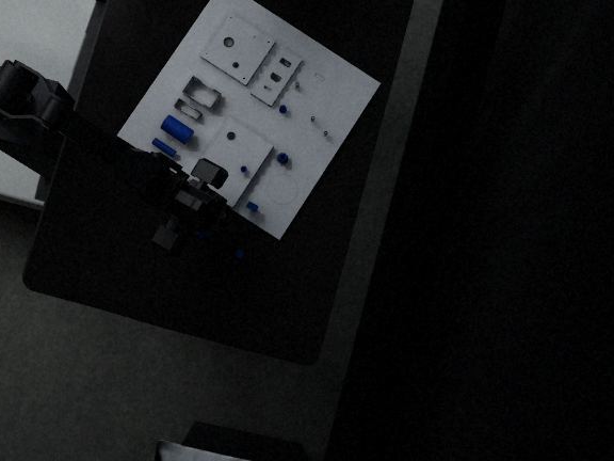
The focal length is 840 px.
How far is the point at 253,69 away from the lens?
5.583 feet

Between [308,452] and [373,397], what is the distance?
0.25 m

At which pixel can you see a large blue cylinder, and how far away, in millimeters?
(179, 133), 1657 millimeters

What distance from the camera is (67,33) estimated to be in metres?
2.29

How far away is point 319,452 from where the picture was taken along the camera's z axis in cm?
251.0

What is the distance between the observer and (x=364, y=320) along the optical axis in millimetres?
2555

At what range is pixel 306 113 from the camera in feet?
5.60

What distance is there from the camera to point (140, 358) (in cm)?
250.8

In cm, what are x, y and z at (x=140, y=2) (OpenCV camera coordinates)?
(-33.8, -46.1, 171.7)

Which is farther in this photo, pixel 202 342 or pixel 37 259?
pixel 202 342

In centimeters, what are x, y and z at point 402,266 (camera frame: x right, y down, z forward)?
(29.1, 10.9, 256.1)

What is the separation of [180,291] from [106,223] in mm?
199

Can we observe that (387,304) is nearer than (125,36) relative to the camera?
No

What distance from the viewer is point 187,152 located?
5.534 ft

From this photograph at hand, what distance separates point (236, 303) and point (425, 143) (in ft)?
3.79

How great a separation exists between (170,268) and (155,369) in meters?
0.92

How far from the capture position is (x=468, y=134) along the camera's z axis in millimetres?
2606

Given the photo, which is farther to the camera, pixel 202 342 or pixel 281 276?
pixel 202 342
